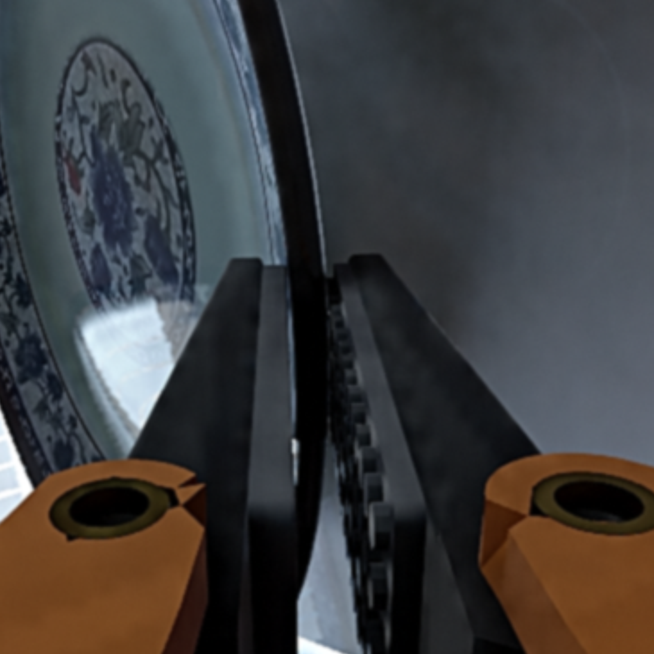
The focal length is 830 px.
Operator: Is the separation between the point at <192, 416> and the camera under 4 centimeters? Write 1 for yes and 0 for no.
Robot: 0
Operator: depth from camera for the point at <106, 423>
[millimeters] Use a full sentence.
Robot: Along the camera's viewing axis, the point at <106, 423> is 218 millimeters out.
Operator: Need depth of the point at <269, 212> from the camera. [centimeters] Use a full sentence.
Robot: The camera is separated from the point at <269, 212> by 12.4 centimeters.
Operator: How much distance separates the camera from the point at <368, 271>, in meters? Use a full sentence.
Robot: The depth of the point at <368, 271> is 0.101 meters.
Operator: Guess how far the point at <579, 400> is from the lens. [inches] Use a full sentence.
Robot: The distance between the lens and the point at <579, 400> is 6.6 inches.
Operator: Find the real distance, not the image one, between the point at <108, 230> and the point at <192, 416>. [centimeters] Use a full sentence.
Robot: The real-world distance between the point at <108, 230> and the point at <192, 416> is approximately 13.8 centimeters.
